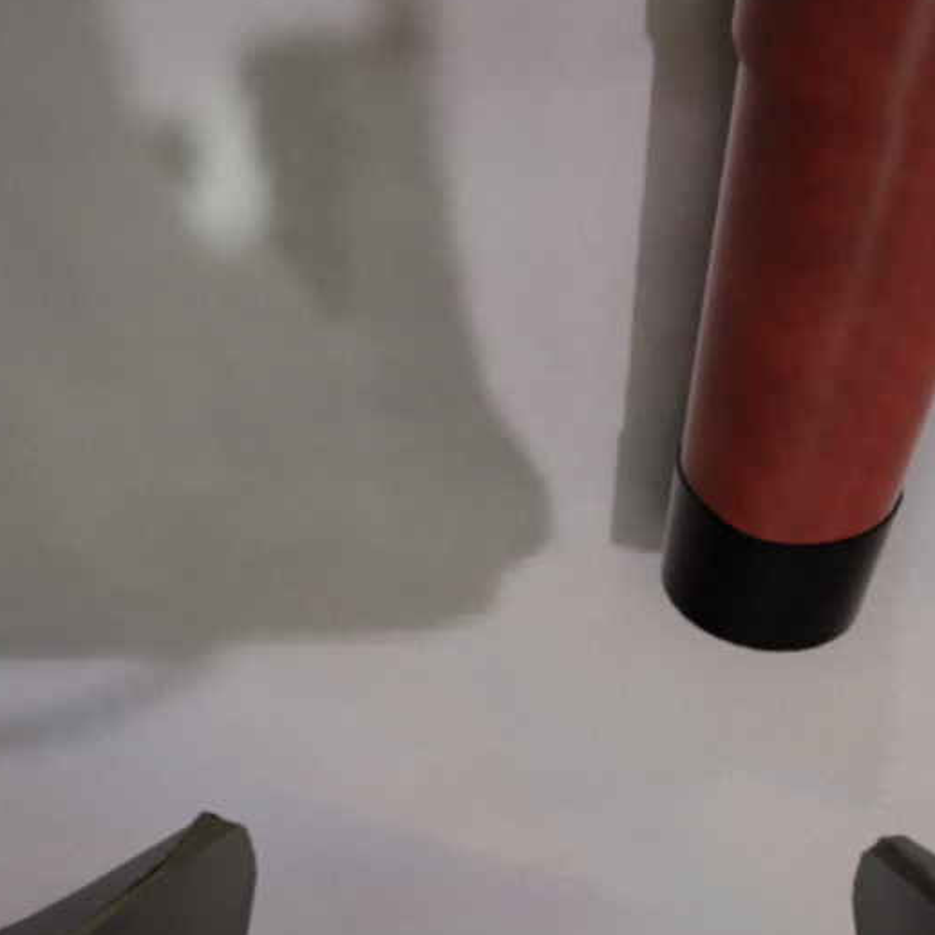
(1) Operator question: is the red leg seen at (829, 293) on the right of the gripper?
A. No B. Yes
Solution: B. Yes
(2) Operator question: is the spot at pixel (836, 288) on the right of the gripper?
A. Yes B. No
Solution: A. Yes
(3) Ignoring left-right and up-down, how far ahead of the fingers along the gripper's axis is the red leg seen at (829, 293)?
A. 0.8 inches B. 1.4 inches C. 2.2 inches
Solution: C. 2.2 inches
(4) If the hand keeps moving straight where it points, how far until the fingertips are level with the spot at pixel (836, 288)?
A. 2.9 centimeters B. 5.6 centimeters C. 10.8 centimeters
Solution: B. 5.6 centimeters
